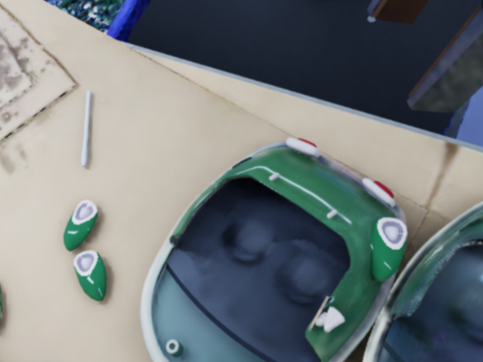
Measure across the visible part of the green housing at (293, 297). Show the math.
True size ≈ 13.2 cm
Edges: (176, 224), (362, 340)
Size in pixels = √((362 - 176)² + (340 - 224)²) = 219 px
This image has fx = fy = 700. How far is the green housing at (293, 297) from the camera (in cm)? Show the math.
Depth = focal length · true size / size in pixels = 700 · 13.2 / 219 = 42.2 cm
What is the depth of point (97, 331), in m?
0.497
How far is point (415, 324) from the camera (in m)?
0.416
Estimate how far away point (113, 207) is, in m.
0.547
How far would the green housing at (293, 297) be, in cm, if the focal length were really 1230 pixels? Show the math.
Depth = focal length · true size / size in pixels = 1230 · 13.2 / 219 = 74.1 cm
